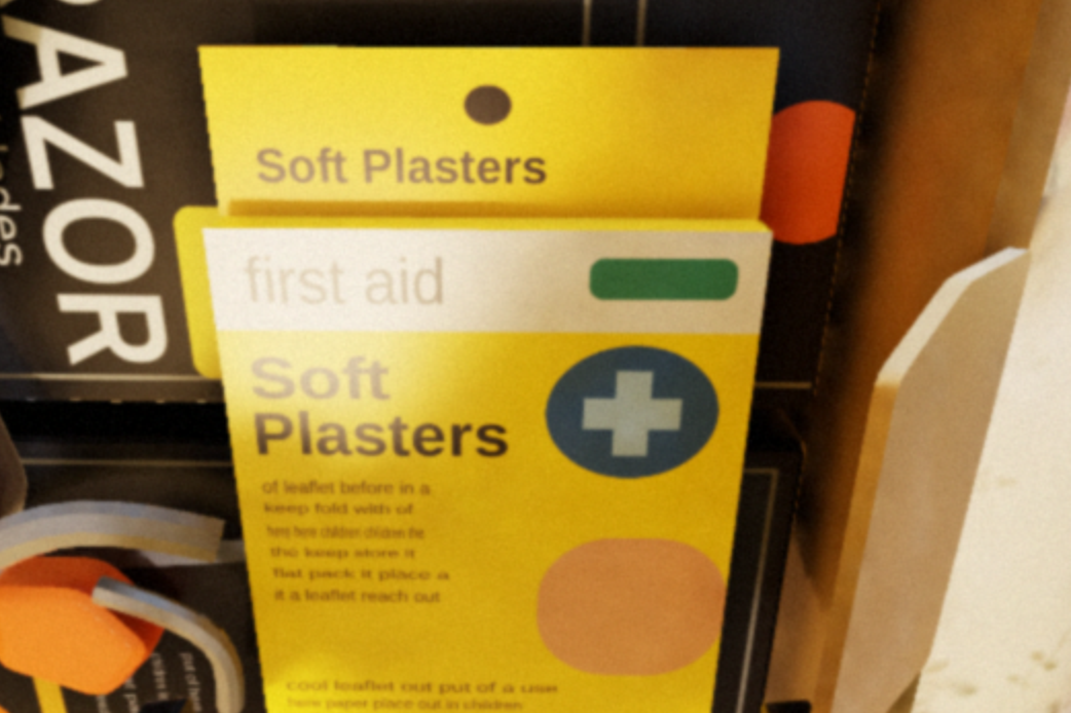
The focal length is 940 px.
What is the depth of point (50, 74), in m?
0.142
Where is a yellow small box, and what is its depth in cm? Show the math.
Pixel: (484, 222)
Opposite edges: (226, 402), (750, 402)
Apparent size = 750 - 226 = 524 px
Physical size ≈ 7.6 cm
Distance = focal length × physical size / apparent size = 940 × 7.6 / 524 = 13.6 cm
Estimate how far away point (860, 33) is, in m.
0.137
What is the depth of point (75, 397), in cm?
16.5
